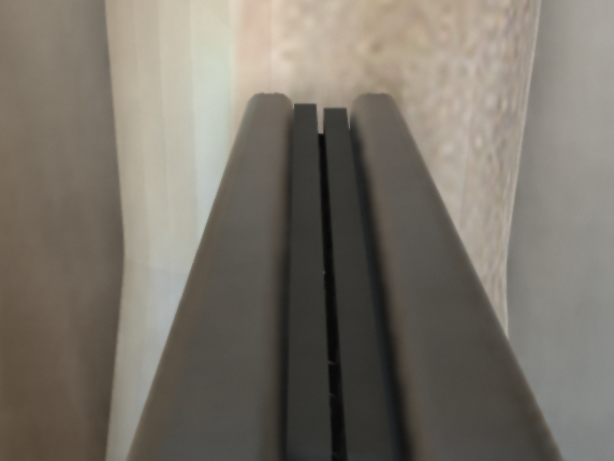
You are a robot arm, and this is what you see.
If I'm looking through this camera, how far away is pixel x=298, y=283 in cm? Leave out the unit.
5.6
If I'm looking through this camera, how far away is pixel x=516, y=220 in cm? Leave out the unit.
16.4
If I'm looking through this camera, how far away is pixel x=529, y=204 in cm? Leave out the unit.
16.3
If I'm looking through this camera, how far away is pixel x=478, y=100 in cm? Leave out the unit.
11.3
If I'm looking through this camera, how far away is pixel x=541, y=33 in cm? Leave out the unit.
16.1
